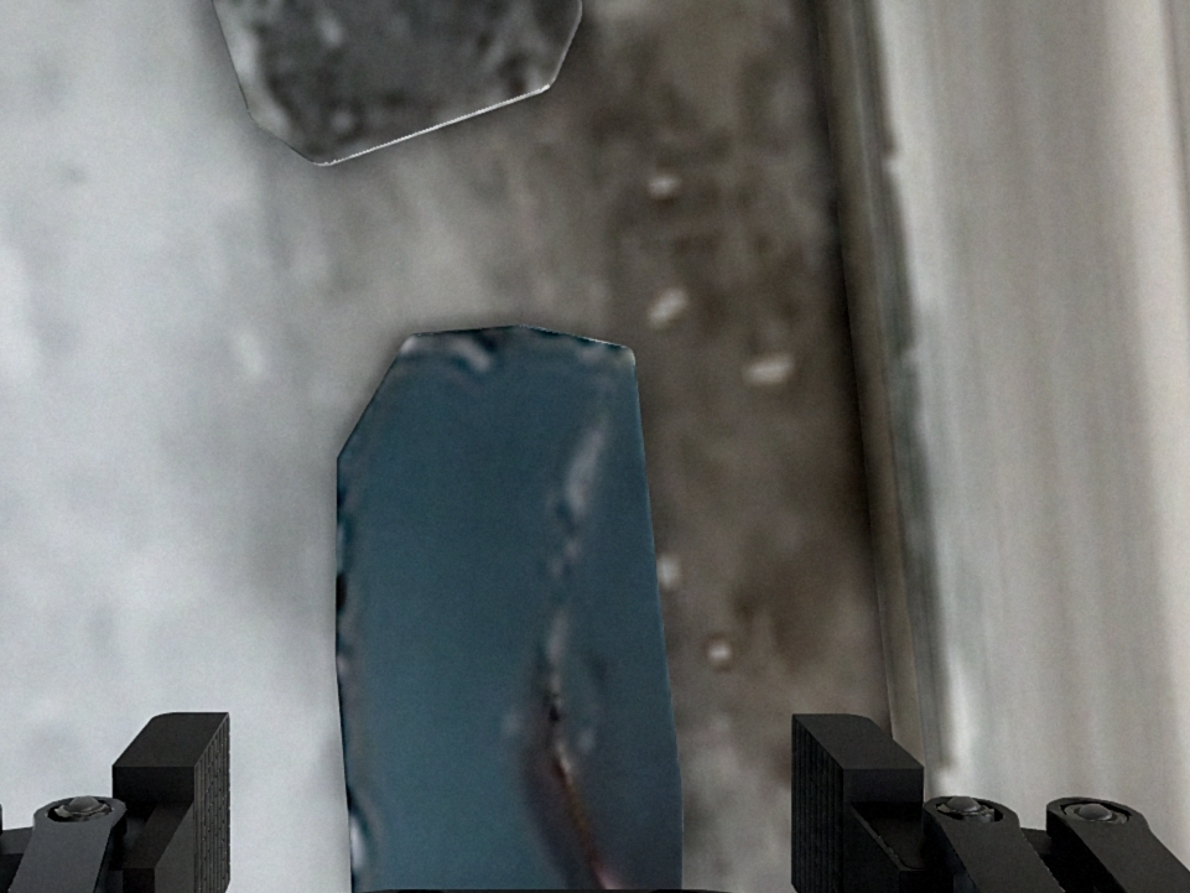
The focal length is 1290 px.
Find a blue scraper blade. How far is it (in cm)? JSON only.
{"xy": [483, 696], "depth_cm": 17.0}
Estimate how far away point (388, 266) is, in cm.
17.0
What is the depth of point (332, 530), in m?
0.174
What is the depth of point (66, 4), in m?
0.172
